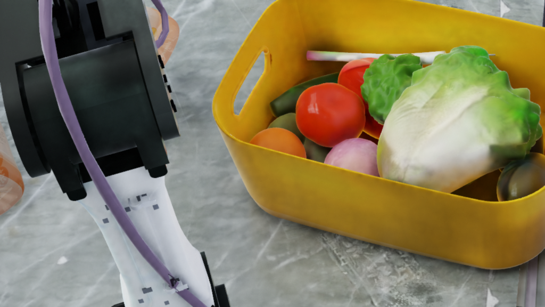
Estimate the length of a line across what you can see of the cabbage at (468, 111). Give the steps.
Real size ≈ 14.1 cm
Opposite edges: (376, 154), (521, 87)
Apparent size = √((521 - 376)² + (154 - 87)²) = 160 px
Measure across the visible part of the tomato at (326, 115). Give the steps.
Real size ≈ 6.5 cm
Opposite edges: (295, 115), (364, 115)
Apparent size = 364 - 295 = 69 px
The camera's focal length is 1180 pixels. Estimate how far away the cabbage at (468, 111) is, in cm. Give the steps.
Distance = focal length · real size / apparent size = 1180 · 14.1 / 160 = 104.0 cm
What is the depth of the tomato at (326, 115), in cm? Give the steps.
Distance = focal length · real size / apparent size = 1180 · 6.5 / 69 = 111.2 cm
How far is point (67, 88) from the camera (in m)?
0.67
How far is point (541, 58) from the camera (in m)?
1.11
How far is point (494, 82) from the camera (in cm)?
104.7
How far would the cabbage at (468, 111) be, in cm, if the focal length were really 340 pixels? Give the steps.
Distance = focal length · real size / apparent size = 340 · 14.1 / 160 = 30.0 cm
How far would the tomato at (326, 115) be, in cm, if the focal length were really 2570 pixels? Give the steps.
Distance = focal length · real size / apparent size = 2570 · 6.5 / 69 = 242.1 cm
